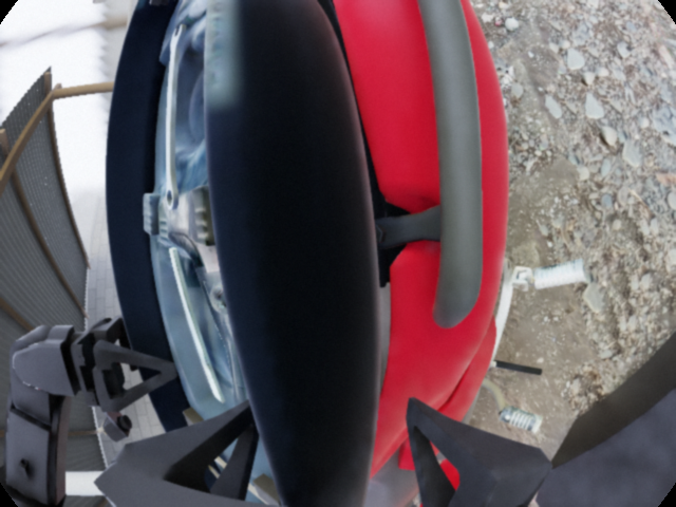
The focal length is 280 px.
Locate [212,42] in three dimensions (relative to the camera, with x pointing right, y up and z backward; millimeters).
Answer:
(-34, 57, -56)

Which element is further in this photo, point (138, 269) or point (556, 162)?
point (556, 162)

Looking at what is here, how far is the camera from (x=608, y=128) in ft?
1.171

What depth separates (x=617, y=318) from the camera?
1.247 ft

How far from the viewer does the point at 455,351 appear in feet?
0.662

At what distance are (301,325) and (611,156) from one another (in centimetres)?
69.3

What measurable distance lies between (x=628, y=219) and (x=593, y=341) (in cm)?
28.1

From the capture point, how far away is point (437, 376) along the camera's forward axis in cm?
21.1

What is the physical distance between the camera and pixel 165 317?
8.63 inches

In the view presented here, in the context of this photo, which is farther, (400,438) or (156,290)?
(400,438)

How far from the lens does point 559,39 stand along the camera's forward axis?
0.388 metres

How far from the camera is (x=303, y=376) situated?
7.4cm

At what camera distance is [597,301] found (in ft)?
1.398

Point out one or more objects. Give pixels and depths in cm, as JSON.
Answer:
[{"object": "silver open end wrench", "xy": [171, 179], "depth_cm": 15.3}, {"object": "silver bar", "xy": [186, 306], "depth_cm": 17.7}]

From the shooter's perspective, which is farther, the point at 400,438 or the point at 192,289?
the point at 400,438

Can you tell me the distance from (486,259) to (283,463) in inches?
6.52

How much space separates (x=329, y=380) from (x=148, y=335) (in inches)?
9.50

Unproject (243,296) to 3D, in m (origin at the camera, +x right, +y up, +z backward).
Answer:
(-0.022, -0.010, -0.062)
